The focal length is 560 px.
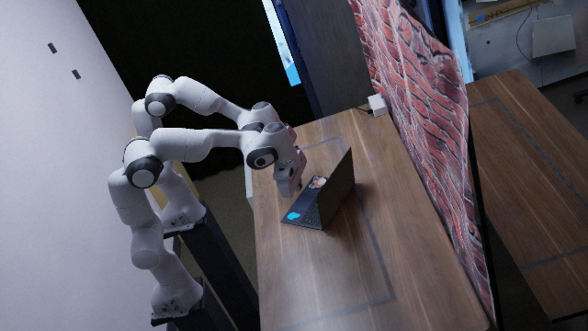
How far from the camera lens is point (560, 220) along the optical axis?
199.0cm

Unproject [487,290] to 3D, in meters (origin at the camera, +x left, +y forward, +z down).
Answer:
(-0.589, 1.706, 0.379)

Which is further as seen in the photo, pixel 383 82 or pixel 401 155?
pixel 383 82

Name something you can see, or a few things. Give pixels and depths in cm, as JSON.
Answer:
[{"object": "laptop", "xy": [311, 209], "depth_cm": 238.8}, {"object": "white power outlet box", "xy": [378, 111], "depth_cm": 277.0}]

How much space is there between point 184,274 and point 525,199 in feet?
4.344

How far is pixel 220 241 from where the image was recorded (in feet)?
8.820

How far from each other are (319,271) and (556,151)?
1079mm

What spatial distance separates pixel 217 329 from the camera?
7.341 feet

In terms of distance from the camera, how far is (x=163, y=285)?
2.095m

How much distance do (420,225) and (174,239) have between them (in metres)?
2.150

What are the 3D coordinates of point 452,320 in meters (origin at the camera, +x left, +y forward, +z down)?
(-0.501, 1.771, 0.490)

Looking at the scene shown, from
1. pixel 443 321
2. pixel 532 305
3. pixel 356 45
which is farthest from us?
pixel 356 45

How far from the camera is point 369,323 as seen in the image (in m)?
1.861

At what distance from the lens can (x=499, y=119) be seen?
2.538 meters

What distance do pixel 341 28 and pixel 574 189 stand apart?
2.035 metres

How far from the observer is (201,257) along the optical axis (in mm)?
2684

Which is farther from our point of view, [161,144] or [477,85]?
[477,85]

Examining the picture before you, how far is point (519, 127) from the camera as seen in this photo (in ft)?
8.037
